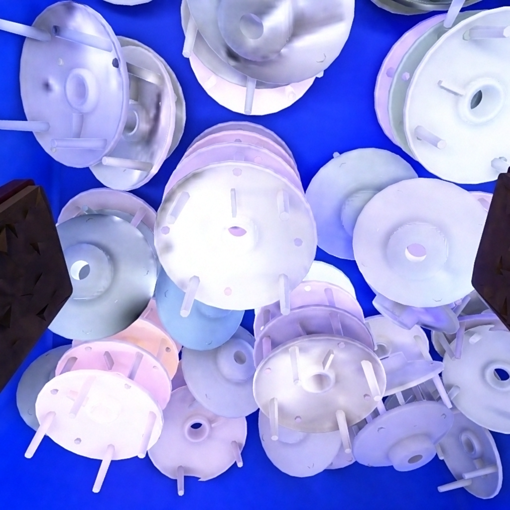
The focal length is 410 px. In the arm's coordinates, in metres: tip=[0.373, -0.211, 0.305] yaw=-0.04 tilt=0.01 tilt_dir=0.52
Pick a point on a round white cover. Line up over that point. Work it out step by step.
Round white cover: pixel (197, 249)
Where the gripper would land: (260, 91)
Error right in the picture: about -0.037 m
Error up in the picture: about -0.070 m
Picture right, in the arm's axes = (cos(yaw), sin(yaw)) = (cos(-0.04), sin(-0.04)) = (0.999, -0.040)
Picture up, in the arm's axes = (-sin(yaw), cos(yaw)) = (0.040, 0.999)
Move = error right * picture right + error up * picture up = -0.037 * (0.999, -0.040) + (-0.070) * (0.040, 0.999) = (-0.040, -0.068) m
Target = tip + move = (0.373, -0.211) + (-0.040, -0.068) = (0.333, -0.279) m
Length of the move = sqrt((-0.040)^2 + (-0.068)^2) = 0.079 m
Lined up before moving (within 0.02 m)? 0.079 >= 0.02, so no
